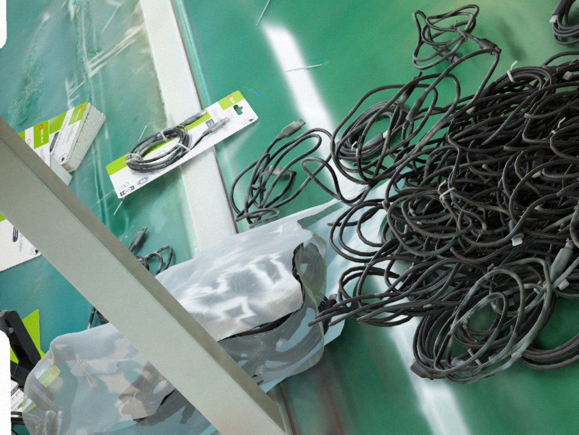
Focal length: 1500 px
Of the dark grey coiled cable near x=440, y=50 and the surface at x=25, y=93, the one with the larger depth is the surface at x=25, y=93.
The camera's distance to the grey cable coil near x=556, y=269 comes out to 1.10 m.
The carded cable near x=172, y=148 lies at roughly 1.69 m from the camera.
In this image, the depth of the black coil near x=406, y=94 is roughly 1.31 m.
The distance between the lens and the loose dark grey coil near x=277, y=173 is 1.54 m.
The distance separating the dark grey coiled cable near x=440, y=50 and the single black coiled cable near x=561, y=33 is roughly 0.13 m.
